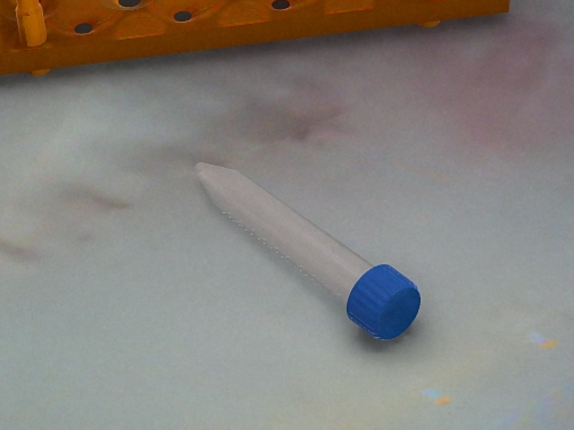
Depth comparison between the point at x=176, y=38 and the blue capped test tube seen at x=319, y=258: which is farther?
the point at x=176, y=38
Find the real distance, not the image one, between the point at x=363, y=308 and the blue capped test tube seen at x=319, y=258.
2.6 cm
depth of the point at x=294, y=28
62.6 cm
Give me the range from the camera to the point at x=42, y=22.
61.1 cm
